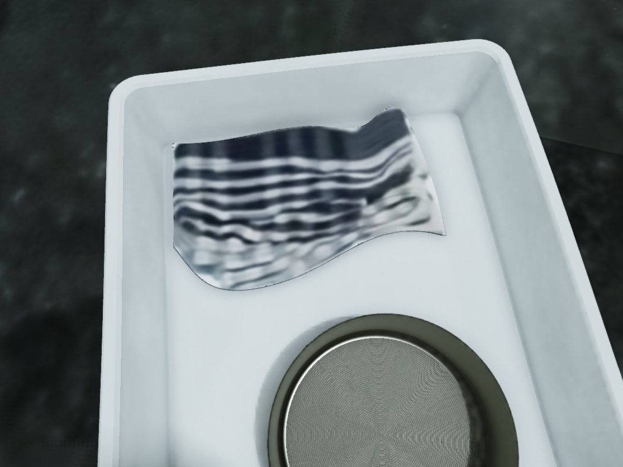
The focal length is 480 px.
Distance between the spot at (460, 125) and the spot at (534, 175) please
(Unit: cm)
It comes to 8.4 centimetres.
Does the spot at (304, 314) fall at a range of less than 20 centimetres from the camera? Yes or no?
No.
What depth would a depth sensor at the camera report for the spot at (137, 337), in cm?
It's 24.8 centimetres away.
How far does the camera sit from the spot at (215, 377), in cm?
27.4 centimetres from the camera.
